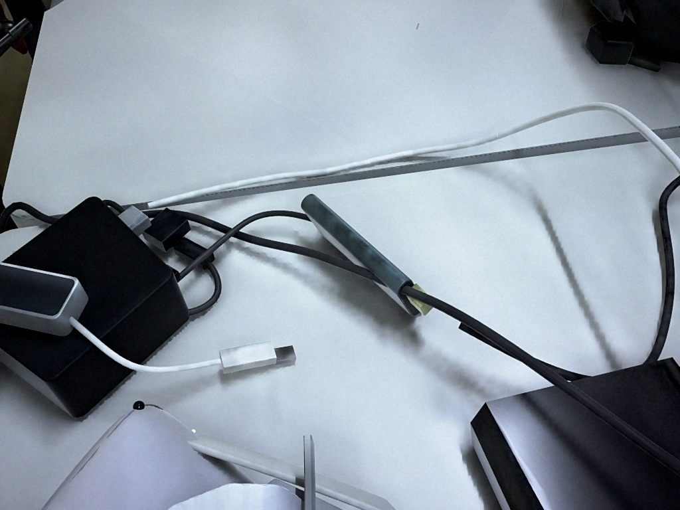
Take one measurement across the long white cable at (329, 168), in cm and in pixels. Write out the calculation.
Actual size ≈ 27.7 cm
Edge pixels: (147, 203), (497, 136)
Size in the image = √((497 − 147)² + (203 − 136)²) = 356 px
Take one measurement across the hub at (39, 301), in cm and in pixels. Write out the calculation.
Actual size ≈ 3.7 cm
Edge pixels: (34, 330), (46, 271)
Size in the image = √((46 − 34)² + (330 − 271)²) = 60 px
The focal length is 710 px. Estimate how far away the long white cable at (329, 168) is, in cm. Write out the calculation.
Depth = focal length × actual size / size in the image = 710 × 27.7 / 356 = 55.2 cm
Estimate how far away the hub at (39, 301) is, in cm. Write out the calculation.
Depth = focal length × actual size / size in the image = 710 × 3.7 / 60 = 43.8 cm
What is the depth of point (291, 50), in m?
0.705
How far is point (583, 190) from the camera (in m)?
0.563
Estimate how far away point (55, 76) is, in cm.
70.4
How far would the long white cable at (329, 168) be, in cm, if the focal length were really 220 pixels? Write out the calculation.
Depth = focal length × actual size / size in the image = 220 × 27.7 / 356 = 17.1 cm
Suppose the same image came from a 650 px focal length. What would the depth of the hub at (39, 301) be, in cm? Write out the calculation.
Depth = focal length × actual size / size in the image = 650 × 3.7 / 60 = 40.1 cm
